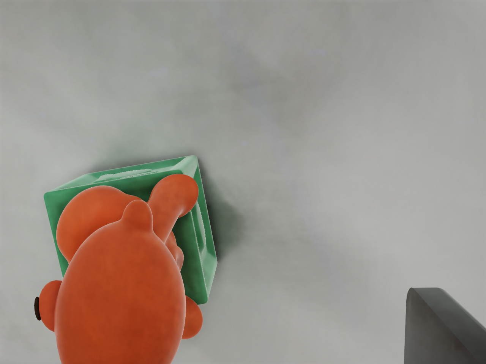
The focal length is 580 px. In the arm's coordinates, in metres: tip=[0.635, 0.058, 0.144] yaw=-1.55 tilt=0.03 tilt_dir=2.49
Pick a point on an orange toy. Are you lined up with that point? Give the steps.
Orange toy: at (92, 305)
Where the gripper would land: (227, 188)
Gap right in the picture: about -0.028 m
Gap up in the picture: about -0.007 m
Picture right, in the arm's axes = (cos(yaw), sin(yaw)) = (cos(-1.55), sin(-1.55)) = (0.021, -1.000)
Picture up, in the arm's axes = (-sin(yaw), cos(yaw)) = (1.000, 0.021)
Move = gap right * picture right + gap up * picture up = -0.028 * (0.021, -1.000) + (-0.007) * (1.000, 0.021) = (-0.008, 0.028) m
New position = tip + move = (0.635, 0.058) + (-0.008, 0.028) = (0.627, 0.086) m
Distance to move = sqrt((-0.008)^2 + 0.028^2) = 0.029 m
Lined up (within 0.02 m)? 0.029 >= 0.02, so no
